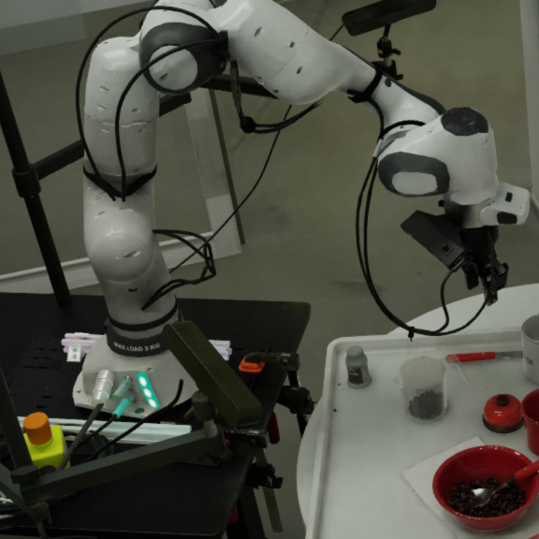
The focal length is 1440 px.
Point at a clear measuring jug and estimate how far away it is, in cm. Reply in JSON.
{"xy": [418, 388], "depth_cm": 236.3}
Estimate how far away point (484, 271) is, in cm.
229.2
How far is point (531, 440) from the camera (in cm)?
230.6
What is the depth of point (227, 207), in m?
4.129
